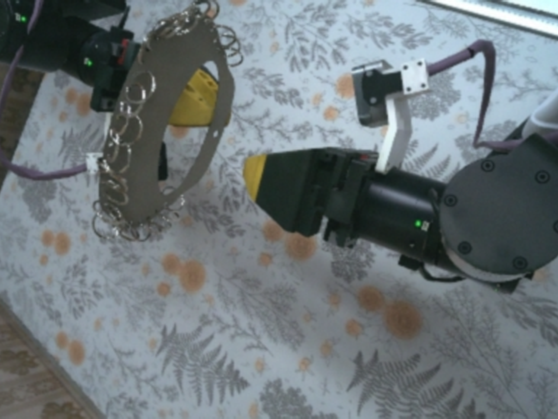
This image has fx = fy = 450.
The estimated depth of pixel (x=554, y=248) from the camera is 201 mm.
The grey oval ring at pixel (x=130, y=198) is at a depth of 344 mm.
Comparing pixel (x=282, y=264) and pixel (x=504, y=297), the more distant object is pixel (x=282, y=264).
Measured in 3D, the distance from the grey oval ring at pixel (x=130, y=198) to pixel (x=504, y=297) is 365 mm.
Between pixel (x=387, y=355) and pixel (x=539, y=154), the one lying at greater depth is pixel (x=387, y=355).
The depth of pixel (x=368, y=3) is 538 mm.
